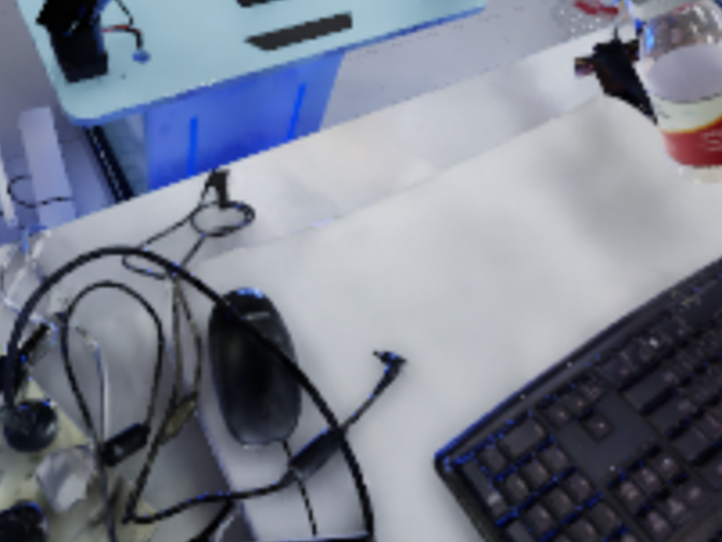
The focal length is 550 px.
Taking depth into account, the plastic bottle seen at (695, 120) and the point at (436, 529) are thirty-seven centimetres apart.
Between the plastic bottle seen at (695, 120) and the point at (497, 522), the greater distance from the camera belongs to the plastic bottle seen at (695, 120).
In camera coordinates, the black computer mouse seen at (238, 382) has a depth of thirty-nine centimetres.
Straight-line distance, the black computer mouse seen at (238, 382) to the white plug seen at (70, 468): thirteen centimetres.
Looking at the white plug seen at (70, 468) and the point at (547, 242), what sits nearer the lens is the white plug seen at (70, 468).
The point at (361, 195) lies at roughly sixty centimetres from the camera.
